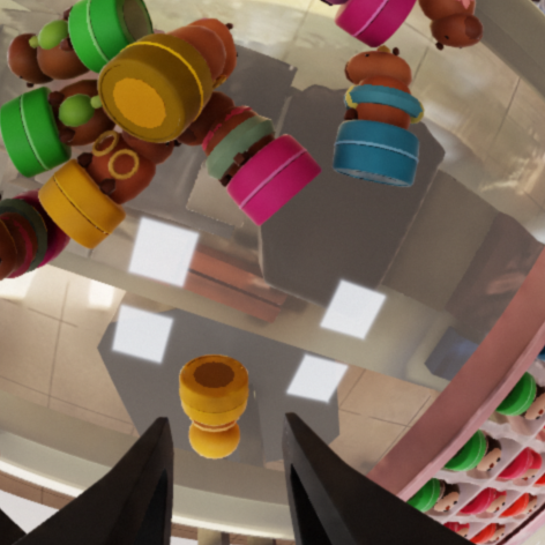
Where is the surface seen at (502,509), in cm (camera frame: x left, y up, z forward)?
(-15.3, -14.6, 17.4)

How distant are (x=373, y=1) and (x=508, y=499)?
263 mm

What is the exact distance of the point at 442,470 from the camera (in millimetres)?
140

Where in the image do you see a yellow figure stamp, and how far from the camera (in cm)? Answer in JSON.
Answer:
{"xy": [223, 435], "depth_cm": 11.8}

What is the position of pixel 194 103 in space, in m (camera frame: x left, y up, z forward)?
(0.015, 0.034, 0.068)

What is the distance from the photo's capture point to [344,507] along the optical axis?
5.3 centimetres

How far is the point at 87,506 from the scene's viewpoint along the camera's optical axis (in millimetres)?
50

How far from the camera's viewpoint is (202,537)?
1.819ft

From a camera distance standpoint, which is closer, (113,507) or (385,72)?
(113,507)

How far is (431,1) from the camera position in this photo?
80mm

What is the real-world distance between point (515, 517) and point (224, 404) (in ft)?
0.808

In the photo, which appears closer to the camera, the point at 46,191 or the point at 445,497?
the point at 46,191

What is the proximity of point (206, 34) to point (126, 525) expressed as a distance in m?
0.100

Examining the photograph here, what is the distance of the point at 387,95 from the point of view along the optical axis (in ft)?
0.268

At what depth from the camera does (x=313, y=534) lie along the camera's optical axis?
0.077 metres

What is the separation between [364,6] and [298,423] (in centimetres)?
10.6

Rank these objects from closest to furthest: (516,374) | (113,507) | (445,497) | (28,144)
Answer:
1. (113,507)
2. (28,144)
3. (516,374)
4. (445,497)

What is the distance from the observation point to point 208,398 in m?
0.104
